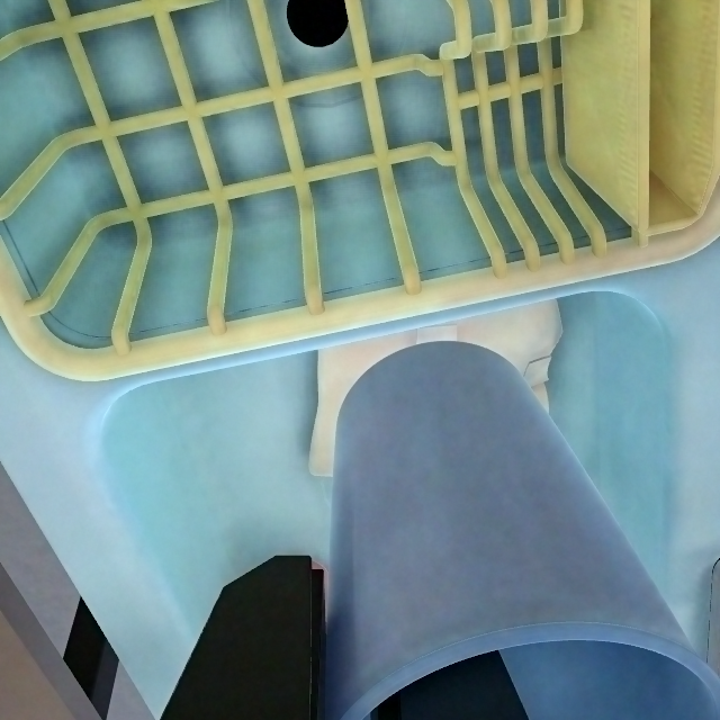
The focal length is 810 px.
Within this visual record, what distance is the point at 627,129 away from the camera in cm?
18.8

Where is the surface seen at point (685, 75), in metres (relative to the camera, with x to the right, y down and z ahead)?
(0.076, -0.067, 0.189)

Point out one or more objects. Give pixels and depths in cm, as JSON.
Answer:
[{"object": "yellow dish rack", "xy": [618, 131], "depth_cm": 19.3}]

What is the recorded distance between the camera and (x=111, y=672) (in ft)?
2.263

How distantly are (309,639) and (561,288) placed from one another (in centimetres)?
14.1

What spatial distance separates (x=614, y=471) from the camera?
0.995 feet

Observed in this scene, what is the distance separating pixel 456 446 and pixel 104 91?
16.9 centimetres

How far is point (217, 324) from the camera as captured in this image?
8.06 inches

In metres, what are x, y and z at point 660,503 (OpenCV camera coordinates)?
(0.098, 0.047, 0.264)

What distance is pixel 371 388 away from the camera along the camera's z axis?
13.7 cm

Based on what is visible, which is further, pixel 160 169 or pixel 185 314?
pixel 160 169

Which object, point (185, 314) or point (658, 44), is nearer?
point (658, 44)

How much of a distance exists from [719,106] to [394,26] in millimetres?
91

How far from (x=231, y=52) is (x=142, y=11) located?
2.6 centimetres

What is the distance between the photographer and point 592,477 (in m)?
0.327

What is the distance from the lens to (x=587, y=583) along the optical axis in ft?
0.298

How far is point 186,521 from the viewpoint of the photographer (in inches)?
11.46

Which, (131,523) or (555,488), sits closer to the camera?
(555,488)
